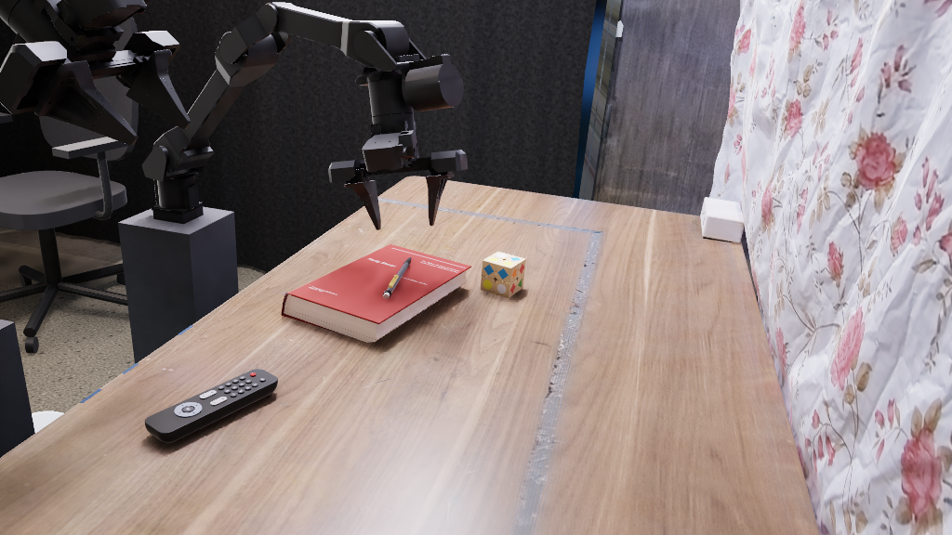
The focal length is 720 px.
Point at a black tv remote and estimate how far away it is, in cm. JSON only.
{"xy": [210, 403], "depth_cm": 73.4}
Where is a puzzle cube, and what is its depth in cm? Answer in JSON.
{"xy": [506, 284], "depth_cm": 107.2}
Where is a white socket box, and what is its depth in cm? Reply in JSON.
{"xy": [715, 218], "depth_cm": 138.6}
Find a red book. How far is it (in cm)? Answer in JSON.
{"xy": [354, 293], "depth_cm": 96.4}
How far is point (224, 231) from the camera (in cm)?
133.7
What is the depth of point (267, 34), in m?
1.043
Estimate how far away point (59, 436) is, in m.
0.701
